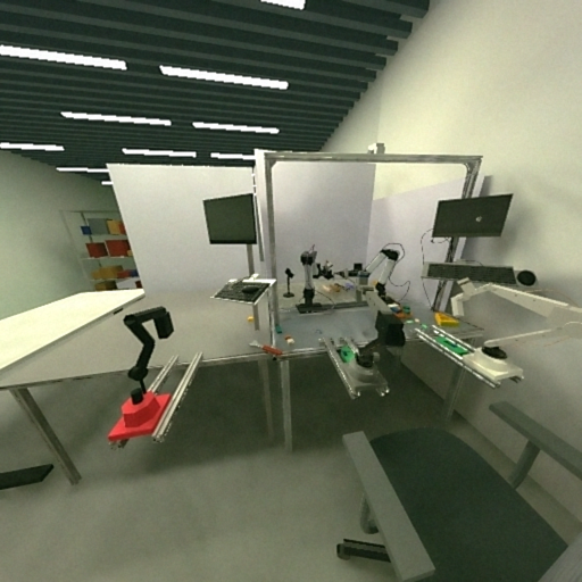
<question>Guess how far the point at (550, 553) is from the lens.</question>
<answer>~48.8 centimeters</answer>
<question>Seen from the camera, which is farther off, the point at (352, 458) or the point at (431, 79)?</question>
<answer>the point at (431, 79)</answer>
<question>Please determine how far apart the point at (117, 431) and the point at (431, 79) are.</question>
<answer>~264.5 centimeters</answer>
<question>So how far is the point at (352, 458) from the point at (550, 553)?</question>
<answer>~56.7 centimeters</answer>
